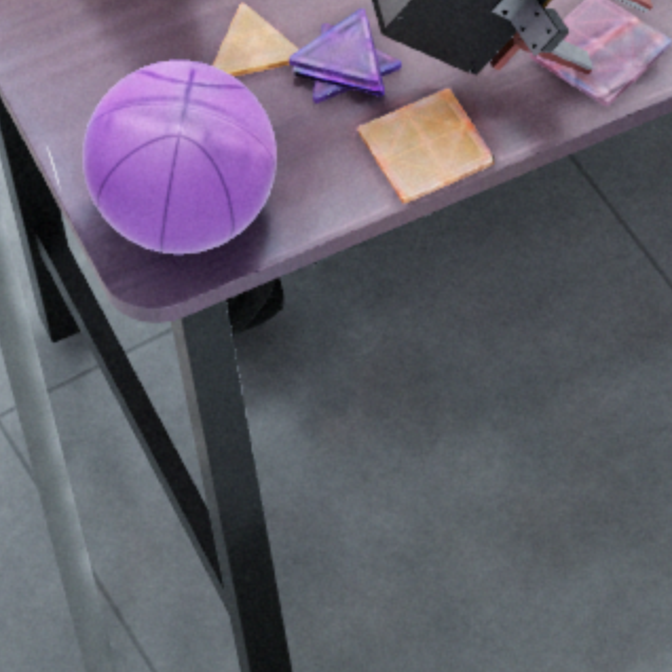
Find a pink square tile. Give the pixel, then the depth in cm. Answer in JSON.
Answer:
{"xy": [618, 45], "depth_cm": 290.7}

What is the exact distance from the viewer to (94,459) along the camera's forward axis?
3635mm

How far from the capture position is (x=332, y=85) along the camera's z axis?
290.7cm

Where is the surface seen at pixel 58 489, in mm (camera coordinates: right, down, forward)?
(-192, 106, 2767)

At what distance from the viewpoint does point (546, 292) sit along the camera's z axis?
3699 mm

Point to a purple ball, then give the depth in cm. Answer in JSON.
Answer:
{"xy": [203, 142], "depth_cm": 273.8}

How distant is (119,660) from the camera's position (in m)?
3.513

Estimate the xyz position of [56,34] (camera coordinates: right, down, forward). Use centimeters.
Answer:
(-20.9, -22.4, 296.4)

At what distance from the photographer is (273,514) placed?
11.764ft

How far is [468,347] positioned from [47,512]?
942 mm

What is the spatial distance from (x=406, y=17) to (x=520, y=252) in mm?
947

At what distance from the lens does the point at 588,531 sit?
3.549 metres

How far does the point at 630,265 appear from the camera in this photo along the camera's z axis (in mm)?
3709

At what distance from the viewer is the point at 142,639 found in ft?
11.559
